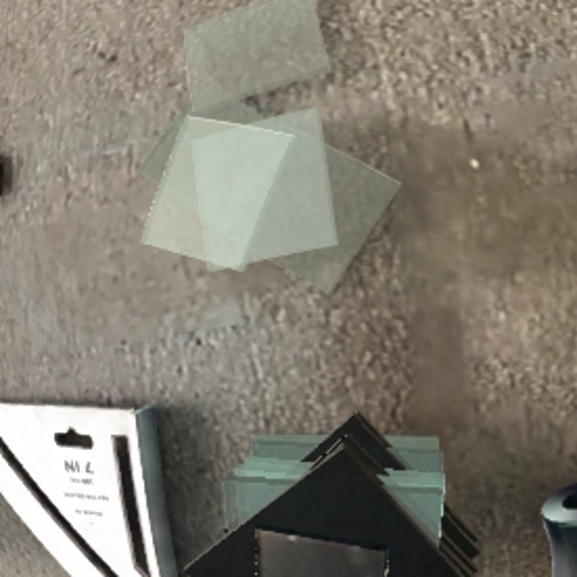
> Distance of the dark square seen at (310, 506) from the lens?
Its depth is about 18.6 cm.
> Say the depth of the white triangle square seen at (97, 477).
I'd say 27.2 cm.
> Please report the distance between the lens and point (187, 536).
Depth: 26.9 cm.
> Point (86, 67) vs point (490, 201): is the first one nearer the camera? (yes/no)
no
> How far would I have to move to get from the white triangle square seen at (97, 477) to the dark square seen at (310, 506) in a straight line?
The distance is about 15.0 cm.
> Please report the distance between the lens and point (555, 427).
Somewhere near 21.6 cm.
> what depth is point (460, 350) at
It's about 22.8 cm away.
